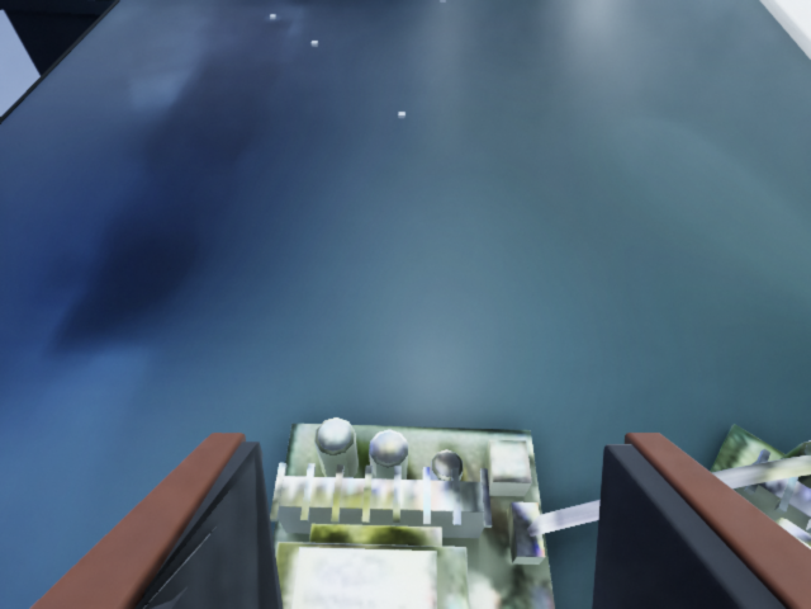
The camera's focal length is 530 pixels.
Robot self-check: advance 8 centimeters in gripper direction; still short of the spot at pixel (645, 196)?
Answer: Yes.
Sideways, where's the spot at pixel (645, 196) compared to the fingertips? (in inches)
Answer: The TCP must translate sideways to align with the spot at pixel (645, 196), by 4.0 inches right.
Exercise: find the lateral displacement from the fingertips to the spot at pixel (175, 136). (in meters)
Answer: The left-right offset of the spot at pixel (175, 136) with respect to the end effector is 0.113 meters left.
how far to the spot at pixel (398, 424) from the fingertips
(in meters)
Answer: Measured from the fingertips, the spot at pixel (398, 424) is 0.095 meters away.
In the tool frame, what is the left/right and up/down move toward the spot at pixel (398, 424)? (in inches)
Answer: The in-plane displacement from the gripper axis to the spot at pixel (398, 424) amounts to 0.2 inches left and 1.0 inches down.
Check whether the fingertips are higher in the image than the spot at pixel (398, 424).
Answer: No.
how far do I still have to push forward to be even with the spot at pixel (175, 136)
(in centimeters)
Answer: Looking down the gripper's axis, the fingertips are behind the spot at pixel (175, 136) by 20.3 centimeters.
